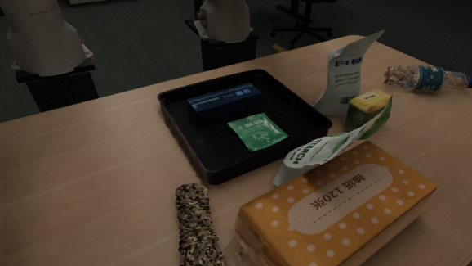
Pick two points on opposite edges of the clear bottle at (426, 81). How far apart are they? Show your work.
Actual size ≈ 6.1 cm
Edges: (425, 90), (428, 66)
Size in the image = √((428 - 425)² + (90 - 66)²) = 24 px
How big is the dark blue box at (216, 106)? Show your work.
Actual size ≈ 16.3 cm
Edges: (188, 114), (262, 94)
Size in the image = √((262 - 188)² + (114 - 94)²) = 77 px
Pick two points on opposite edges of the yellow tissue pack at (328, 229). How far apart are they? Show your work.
Actual size ≈ 14.0 cm
Edges: (288, 180), (358, 265)
Size in the image = √((358 - 288)² + (265 - 180)²) = 110 px
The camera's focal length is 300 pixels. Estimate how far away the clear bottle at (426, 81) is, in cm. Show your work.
Distance = focal length × actual size / size in the image = 300 × 6.1 / 24 = 76.2 cm
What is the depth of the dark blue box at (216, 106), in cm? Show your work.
Distance = focal length × actual size / size in the image = 300 × 16.3 / 77 = 63.5 cm
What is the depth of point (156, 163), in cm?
54.0
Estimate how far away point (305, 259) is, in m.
0.33
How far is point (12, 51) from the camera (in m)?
0.71
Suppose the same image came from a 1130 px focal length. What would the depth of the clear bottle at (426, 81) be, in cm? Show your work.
Distance = focal length × actual size / size in the image = 1130 × 6.1 / 24 = 287.2 cm
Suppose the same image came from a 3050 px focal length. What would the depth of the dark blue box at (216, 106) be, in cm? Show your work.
Distance = focal length × actual size / size in the image = 3050 × 16.3 / 77 = 645.6 cm
